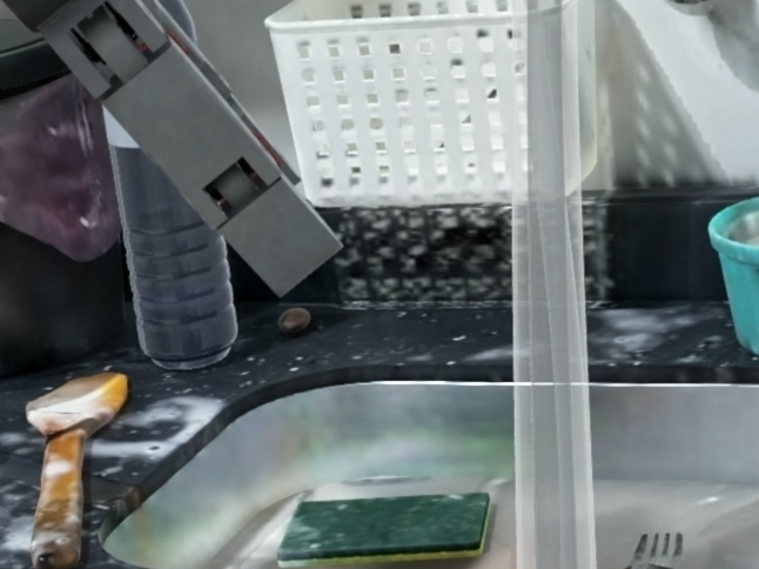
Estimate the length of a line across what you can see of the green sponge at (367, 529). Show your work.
True size ≈ 10.5 cm
Edges: (284, 534), (487, 523)
Size in pixels = √((487 - 284)² + (534 - 523)²) = 203 px
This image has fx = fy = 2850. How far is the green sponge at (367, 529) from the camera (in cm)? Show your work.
Depth = focal length · true size / size in pixels = 2850 · 10.5 / 203 = 147.4 cm
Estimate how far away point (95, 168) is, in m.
1.542
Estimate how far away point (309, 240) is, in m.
1.187
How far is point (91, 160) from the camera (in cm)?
154.1
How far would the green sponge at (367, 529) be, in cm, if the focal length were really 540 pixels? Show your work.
Depth = focal length · true size / size in pixels = 540 · 10.5 / 203 = 27.9 cm
